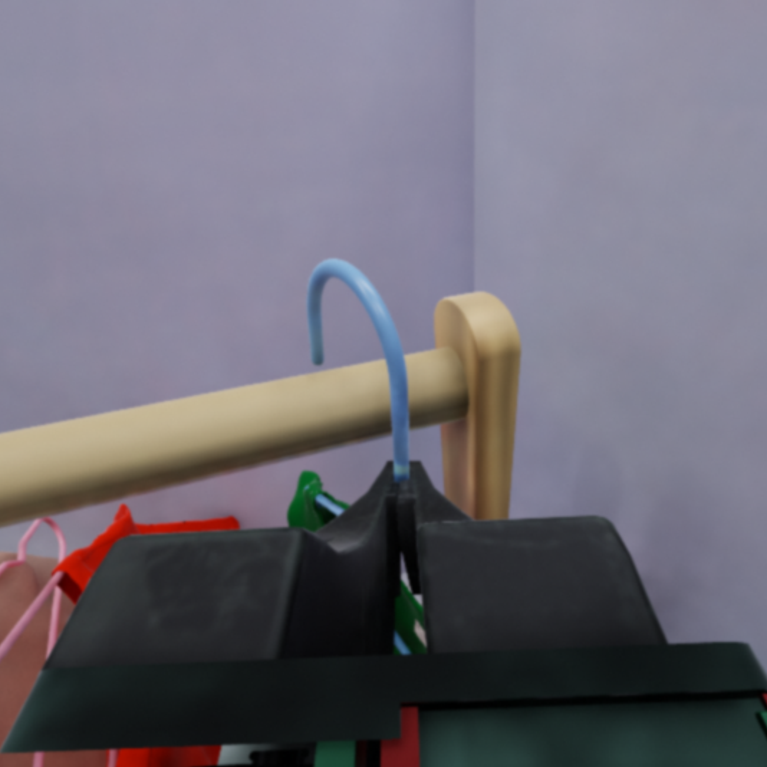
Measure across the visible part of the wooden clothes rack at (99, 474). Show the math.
Actual size ~ 2.9 cm
Opposite edges: (112, 412), (131, 496)
Size in the image = sqrt((131 - 112)**2 + (496 - 412)**2) = 86 px
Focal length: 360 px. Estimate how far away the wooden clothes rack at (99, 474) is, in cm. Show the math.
Depth = focal length * actual size / size in the image = 360 * 2.9 / 86 = 12.1 cm
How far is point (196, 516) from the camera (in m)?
0.486
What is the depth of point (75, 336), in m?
0.350
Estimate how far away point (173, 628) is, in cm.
3.2
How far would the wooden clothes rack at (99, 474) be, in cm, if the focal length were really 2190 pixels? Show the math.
Depth = focal length * actual size / size in the image = 2190 * 2.9 / 86 = 73.8 cm
